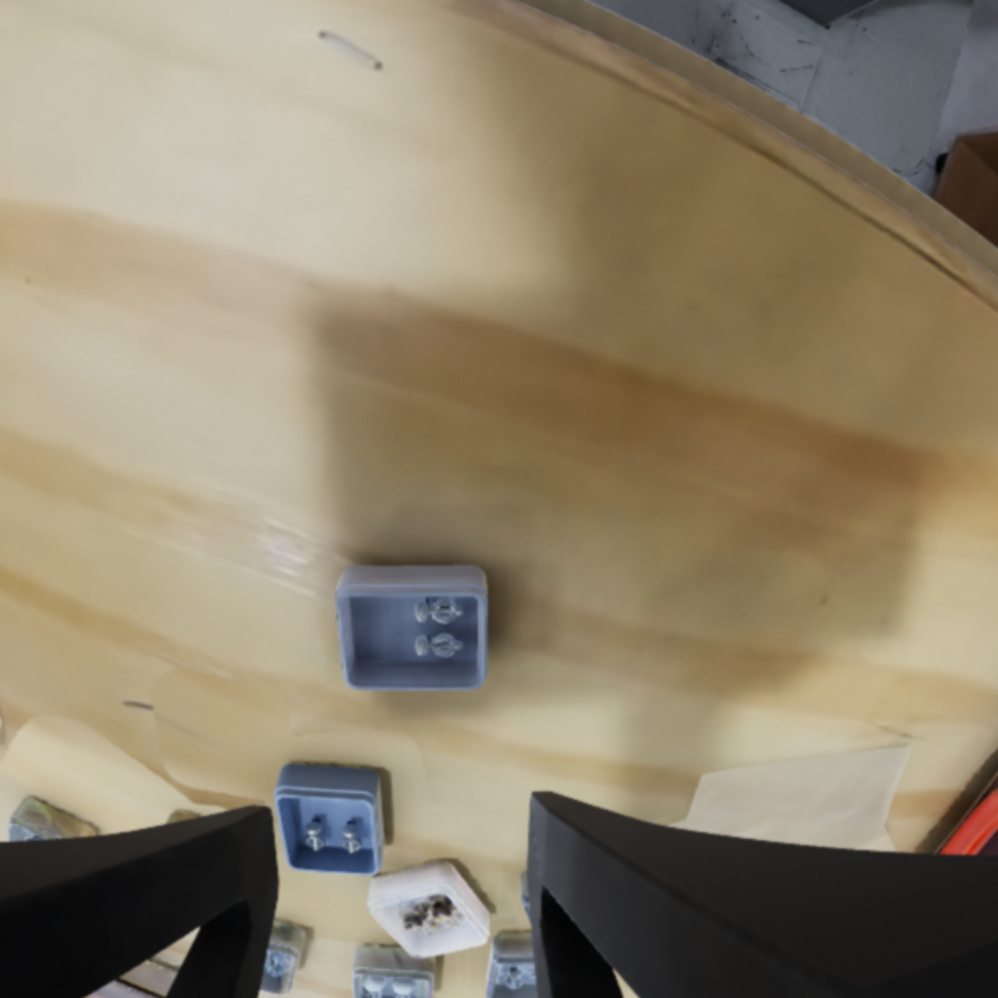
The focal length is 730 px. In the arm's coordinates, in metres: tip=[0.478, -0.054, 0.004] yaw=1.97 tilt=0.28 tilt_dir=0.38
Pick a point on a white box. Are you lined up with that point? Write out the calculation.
White box: pixel (421, 911)
Where the gripper would land: (414, 685)
Offset right in the image ≈ -0.001 m
Offset up in the image ≈ -0.069 m
Image right, in the arm's axes = (cos(yaw), sin(yaw)) = (cos(1.97), sin(1.97)) = (-0.389, 0.921)
Image up, in the arm's axes = (-sin(yaw), cos(yaw)) = (-0.921, -0.389)
Move = offset right × image right + offset up × image up = -0.001 × (-0.389, 0.921) + (-0.069) × (-0.921, -0.389) = (0.064, 0.026) m
Goal = tip + move = (0.478, -0.054) + (0.064, 0.026) = (0.542, -0.028) m
Distance to move = √(0.064² + 0.026²) = 0.069 m
Lined up (within 0.02 m)? 0.069 ≥ 0.02, so no
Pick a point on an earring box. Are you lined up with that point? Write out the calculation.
Earring box: pixel (394, 615)
Where the gripper would land: (414, 685)
Offset right in the image ≈ -0.004 m
Offset up in the image ≈ 0.010 m
Image right, in the arm's axes = (cos(yaw), sin(yaw)) = (cos(1.97), sin(1.97)) = (-0.389, 0.921)
Image up, in the arm's axes = (-sin(yaw), cos(yaw)) = (-0.921, -0.389)
Move = offset right × image right + offset up × image up = -0.004 × (-0.389, 0.921) + 0.010 × (-0.921, -0.389) = (-0.008, -0.008) m
Goal = tip + move = (0.478, -0.054) + (-0.008, -0.008) = (0.470, -0.062) m
Distance to move = √((-0.008)² + (-0.008)²) = 0.011 m
Lined up (within 0.02 m)? 0.011 < 0.02, so yes
